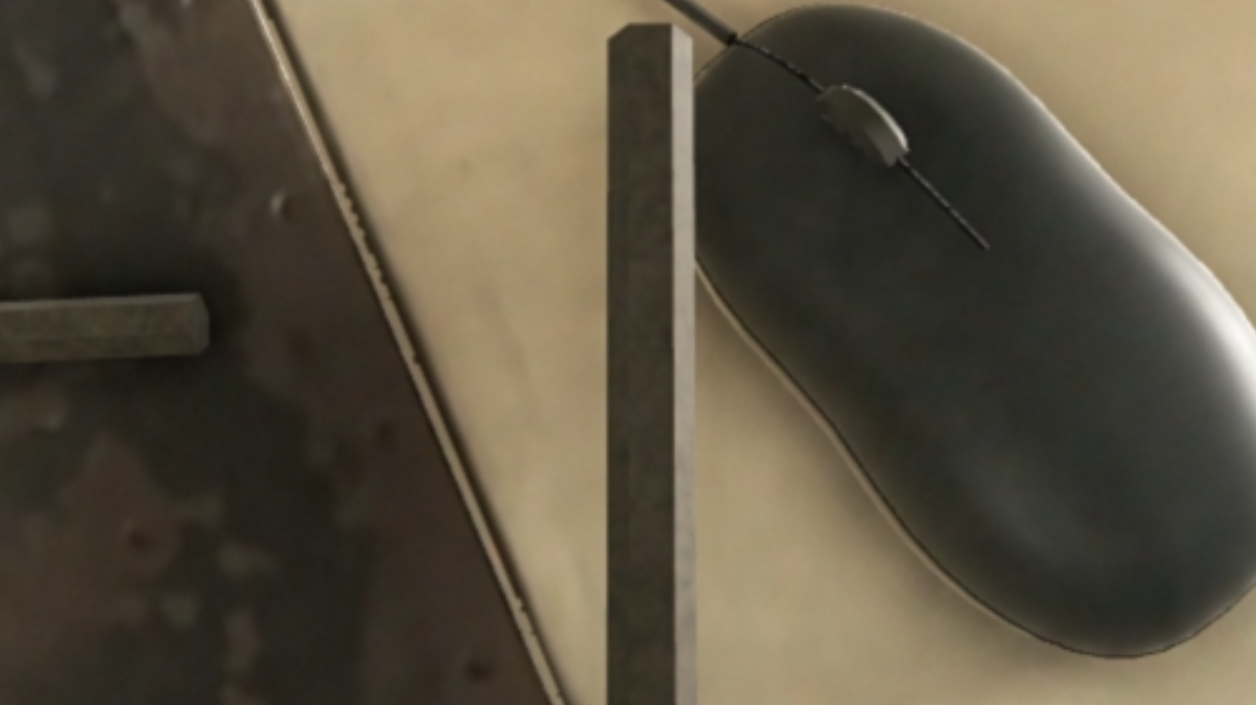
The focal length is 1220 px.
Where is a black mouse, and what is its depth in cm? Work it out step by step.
Location: (1053, 381)
Opposite edges: (710, 60), (1245, 596)
Size in the image = √((1245 − 710)² + (596 − 60)²) = 757 px
True size ≈ 11.8 cm
Distance = focal length × true size / size in the image = 1220 × 11.8 / 757 = 19.0 cm
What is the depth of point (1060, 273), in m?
0.178
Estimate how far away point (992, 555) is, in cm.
18.1
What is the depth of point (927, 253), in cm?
18.0
